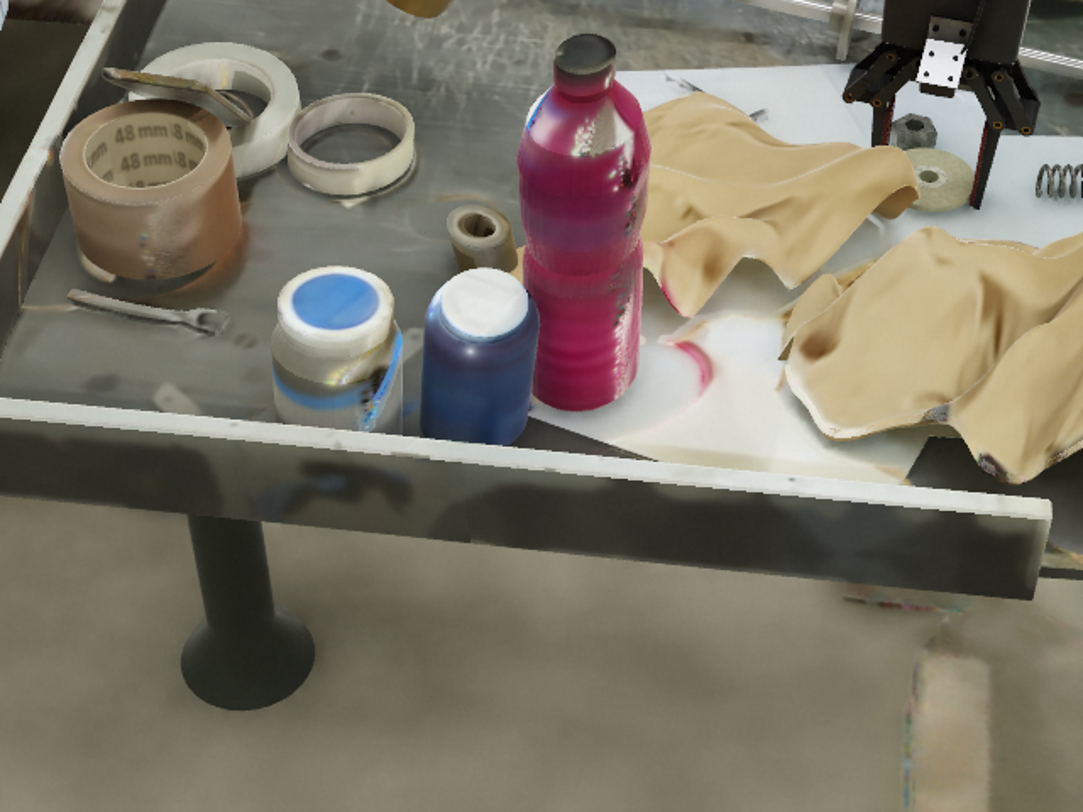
1. Width of the brown packing tape roll at pixel (154,163) greater than 0.08 metres?
Yes.
2. Next, the distance between the brown packing tape roll at pixel (154,163) and the crumpled brown sheet at pixel (689,237).
0.39 metres.
3. The pink plastic bottle at pixel (596,136) from the crumpled brown paper at pixel (977,354), distance?
0.29 metres.
